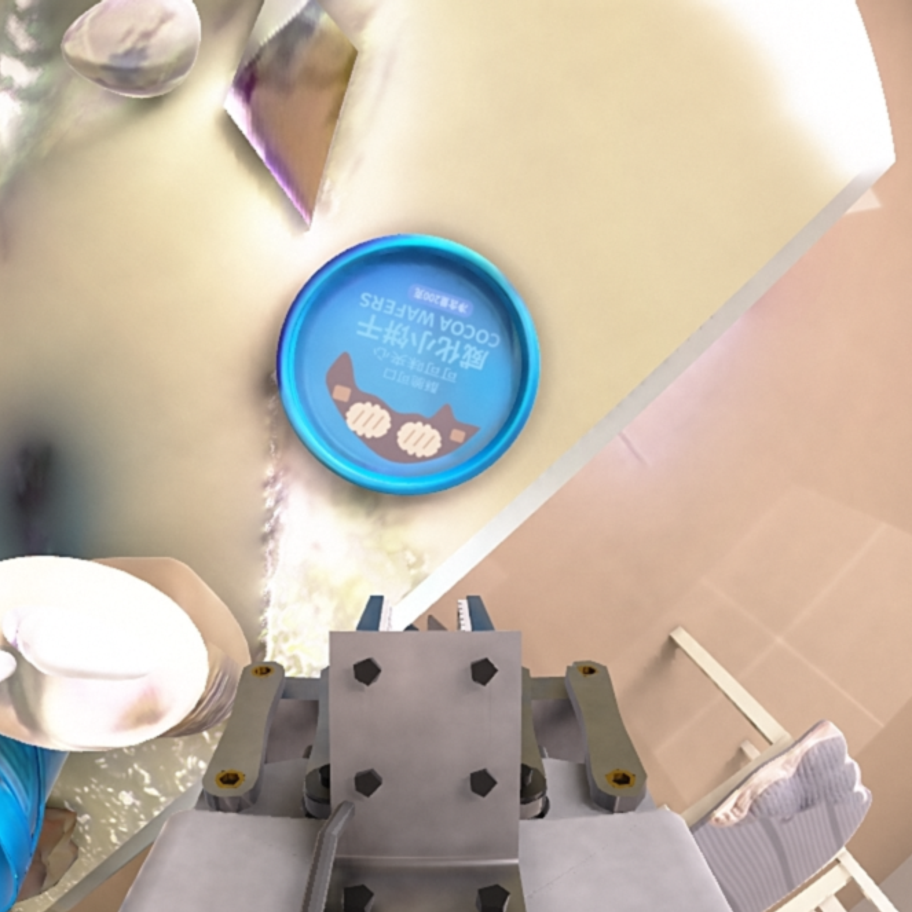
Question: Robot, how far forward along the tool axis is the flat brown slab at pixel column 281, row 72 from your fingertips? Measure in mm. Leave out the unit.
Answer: 79

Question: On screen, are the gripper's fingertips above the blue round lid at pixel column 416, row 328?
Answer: no

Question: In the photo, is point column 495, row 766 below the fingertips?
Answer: yes

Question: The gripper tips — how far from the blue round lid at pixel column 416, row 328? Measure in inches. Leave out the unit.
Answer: 5.2

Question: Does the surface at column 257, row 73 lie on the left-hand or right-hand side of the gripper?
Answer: left

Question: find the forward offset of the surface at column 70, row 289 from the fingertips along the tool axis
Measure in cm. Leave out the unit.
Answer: 7.7

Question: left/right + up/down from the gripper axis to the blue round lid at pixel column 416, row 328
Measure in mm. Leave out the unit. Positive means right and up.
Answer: -4, 103

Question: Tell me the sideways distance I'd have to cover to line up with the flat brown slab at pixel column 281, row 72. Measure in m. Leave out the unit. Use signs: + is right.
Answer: -0.064

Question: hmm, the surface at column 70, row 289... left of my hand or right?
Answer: left

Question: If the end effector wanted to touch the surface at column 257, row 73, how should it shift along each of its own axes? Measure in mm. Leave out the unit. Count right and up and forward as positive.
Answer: -75, 226, 78

